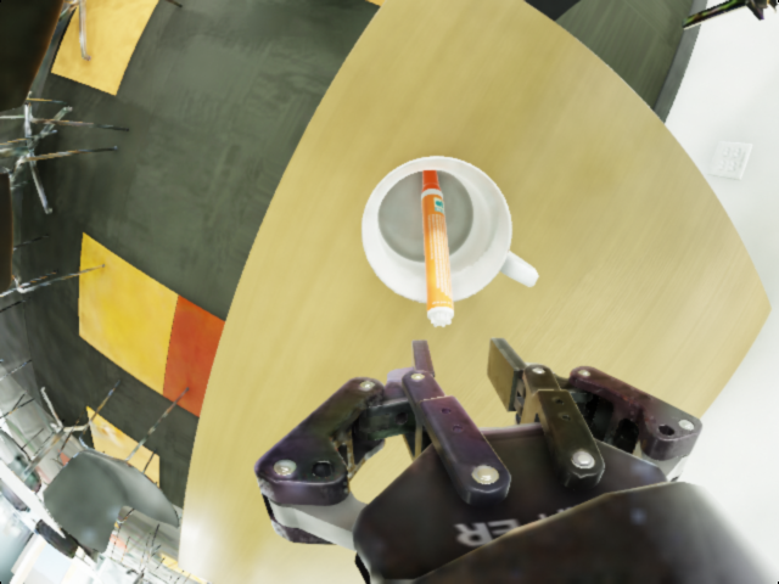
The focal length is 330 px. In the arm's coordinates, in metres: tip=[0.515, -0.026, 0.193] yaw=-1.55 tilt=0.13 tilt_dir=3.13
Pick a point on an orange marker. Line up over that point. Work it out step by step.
Orange marker: pixel (441, 275)
Spot straight below the gripper: (429, 269)
Gap right in the image ≈ -0.003 m
Gap up in the image ≈ 0.026 m
Image right, in the arm's axes = (cos(yaw), sin(yaw)) = (cos(-1.55), sin(-1.55)) = (0.021, -1.000)
Image up, in the arm's axes = (-sin(yaw), cos(yaw)) = (1.000, 0.021)
Move = gap right * image right + gap up * image up = -0.003 * (0.021, -1.000) + 0.026 * (1.000, 0.021) = (0.026, 0.004) m
New position = tip + move = (0.515, -0.026) + (0.026, 0.004) = (0.541, -0.022) m
Distance to move = sqrt(0.026^2 + 0.004^2) = 0.026 m
Lined up already (within 0.02 m)? 0.026 >= 0.02, so no
